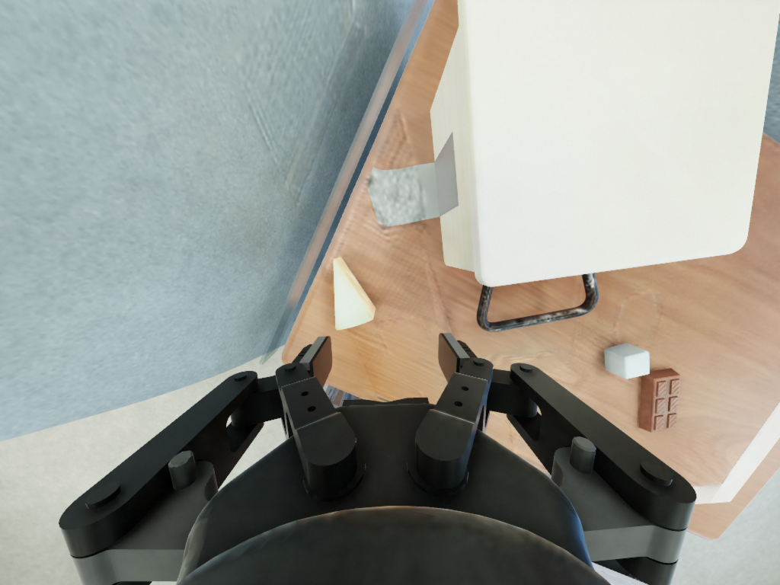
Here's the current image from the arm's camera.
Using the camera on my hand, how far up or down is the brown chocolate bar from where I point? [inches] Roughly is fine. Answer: Nudge it 4in down.
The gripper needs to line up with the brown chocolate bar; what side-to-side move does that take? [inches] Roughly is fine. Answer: 12in to the right, more or less.
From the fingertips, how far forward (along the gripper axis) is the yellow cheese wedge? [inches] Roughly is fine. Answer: The yellow cheese wedge: 2in.
